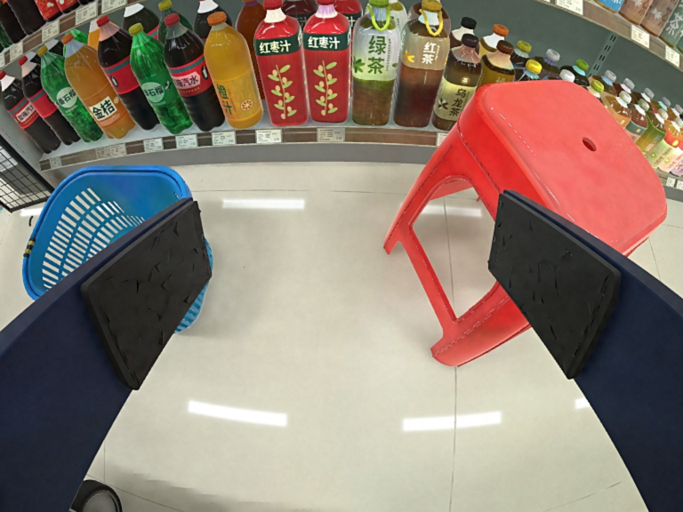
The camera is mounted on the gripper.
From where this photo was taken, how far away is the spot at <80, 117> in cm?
61.2
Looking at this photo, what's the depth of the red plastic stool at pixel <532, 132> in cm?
29.6
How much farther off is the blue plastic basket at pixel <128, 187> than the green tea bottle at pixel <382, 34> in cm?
9.3
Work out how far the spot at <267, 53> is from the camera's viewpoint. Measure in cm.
50.4
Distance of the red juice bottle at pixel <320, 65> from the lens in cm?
54.2
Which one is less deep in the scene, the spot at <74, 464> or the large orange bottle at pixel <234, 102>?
spot at <74, 464>
